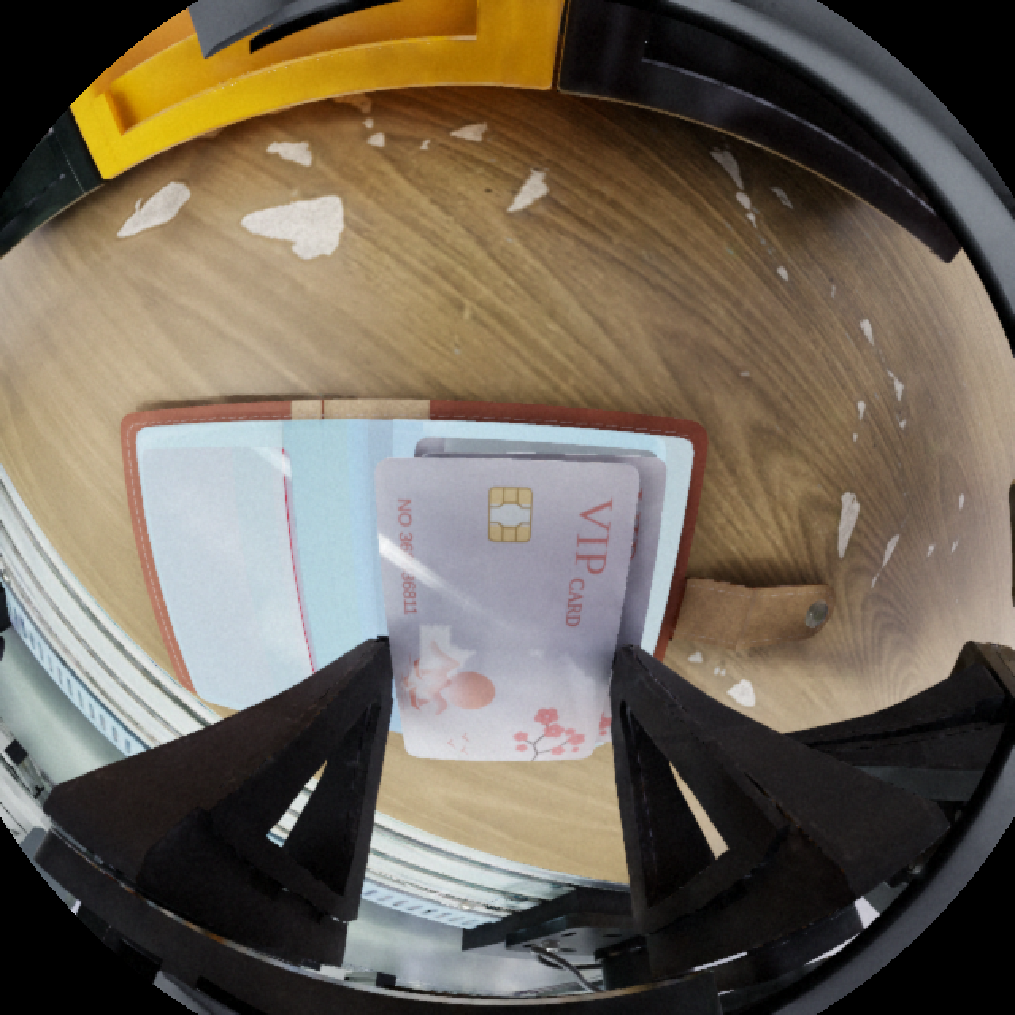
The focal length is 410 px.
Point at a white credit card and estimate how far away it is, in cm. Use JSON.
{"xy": [470, 651], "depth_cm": 9.1}
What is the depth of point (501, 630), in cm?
9.0
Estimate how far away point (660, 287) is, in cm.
8.6
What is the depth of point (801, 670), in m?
0.12
